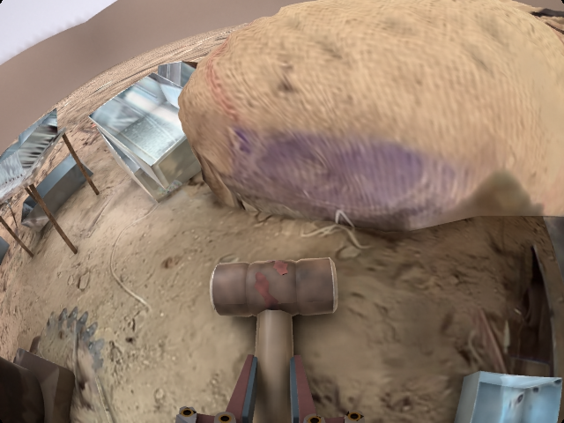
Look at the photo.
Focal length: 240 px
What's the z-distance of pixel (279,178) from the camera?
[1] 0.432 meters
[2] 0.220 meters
[2]
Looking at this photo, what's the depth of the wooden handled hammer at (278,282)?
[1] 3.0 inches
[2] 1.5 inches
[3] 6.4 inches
[3]
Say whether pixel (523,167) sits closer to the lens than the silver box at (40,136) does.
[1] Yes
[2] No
[1]
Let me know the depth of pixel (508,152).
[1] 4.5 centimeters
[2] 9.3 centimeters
[2]
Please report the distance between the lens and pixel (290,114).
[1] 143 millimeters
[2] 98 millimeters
[1]
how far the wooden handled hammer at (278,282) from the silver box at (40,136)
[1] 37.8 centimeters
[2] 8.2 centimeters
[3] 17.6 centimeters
[1]
